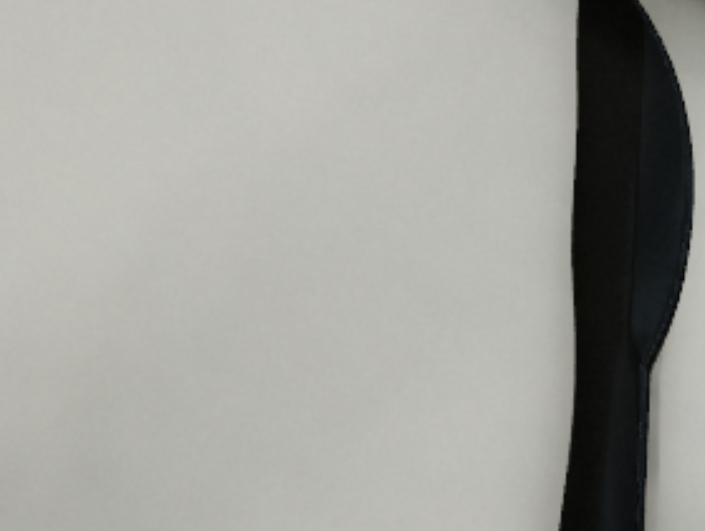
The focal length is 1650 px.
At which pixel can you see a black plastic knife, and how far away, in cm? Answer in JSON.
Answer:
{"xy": [643, 132], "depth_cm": 21.7}

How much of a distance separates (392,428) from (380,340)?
0.01 meters

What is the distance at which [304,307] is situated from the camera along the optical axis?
20.8 cm

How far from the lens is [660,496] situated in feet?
0.62

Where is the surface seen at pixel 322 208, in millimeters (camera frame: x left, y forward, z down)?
(4, 216, -7)

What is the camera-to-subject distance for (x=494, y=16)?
9.15 inches

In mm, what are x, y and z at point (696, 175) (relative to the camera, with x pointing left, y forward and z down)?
(-45, 214, -12)

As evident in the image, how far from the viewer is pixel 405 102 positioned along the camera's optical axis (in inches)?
8.86

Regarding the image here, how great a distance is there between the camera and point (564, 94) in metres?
0.22

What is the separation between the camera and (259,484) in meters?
0.20

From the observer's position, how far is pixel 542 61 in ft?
0.74

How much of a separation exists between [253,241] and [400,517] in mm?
44

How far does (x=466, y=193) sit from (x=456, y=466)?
0.130 ft

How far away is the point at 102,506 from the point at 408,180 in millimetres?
58

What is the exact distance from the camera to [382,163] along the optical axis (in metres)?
0.22
